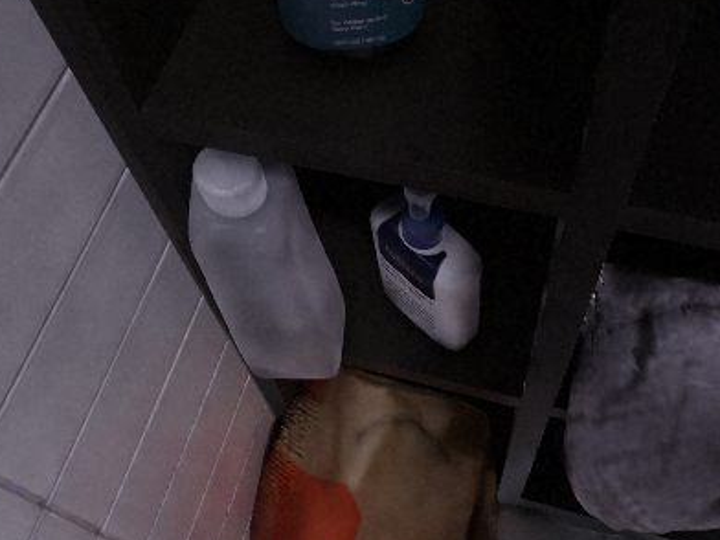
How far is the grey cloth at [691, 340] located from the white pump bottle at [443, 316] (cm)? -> 14.1
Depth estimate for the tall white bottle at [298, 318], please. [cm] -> 45.3
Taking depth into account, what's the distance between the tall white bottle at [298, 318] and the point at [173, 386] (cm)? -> 12.0
